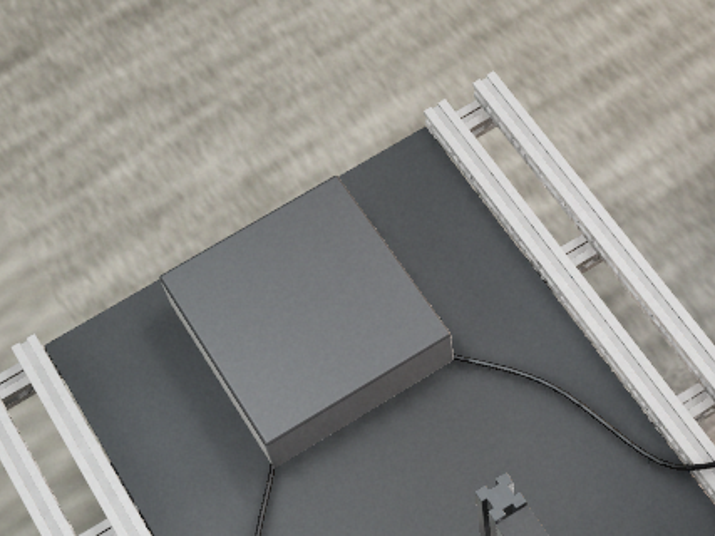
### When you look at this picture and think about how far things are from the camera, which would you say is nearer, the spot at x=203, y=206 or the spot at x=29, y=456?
spot at x=29, y=456

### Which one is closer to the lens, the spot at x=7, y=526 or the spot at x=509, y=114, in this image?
spot at x=509, y=114

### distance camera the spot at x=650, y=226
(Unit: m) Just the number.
2.80

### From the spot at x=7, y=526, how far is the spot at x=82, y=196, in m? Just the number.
0.59

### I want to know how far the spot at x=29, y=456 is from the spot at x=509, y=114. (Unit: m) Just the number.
0.67

